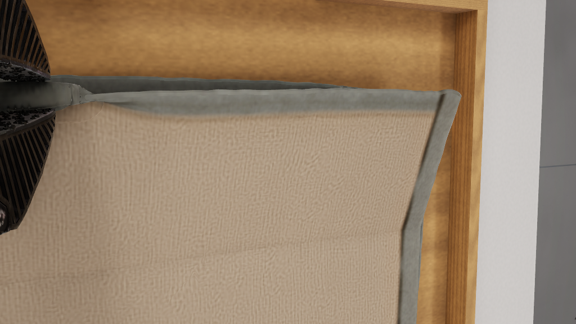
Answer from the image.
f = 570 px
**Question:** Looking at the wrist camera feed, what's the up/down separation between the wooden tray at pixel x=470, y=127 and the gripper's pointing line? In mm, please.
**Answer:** 19 down

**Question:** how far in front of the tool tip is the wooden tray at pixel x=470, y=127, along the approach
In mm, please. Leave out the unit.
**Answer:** 145

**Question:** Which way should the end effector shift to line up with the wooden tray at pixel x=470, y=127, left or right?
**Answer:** right

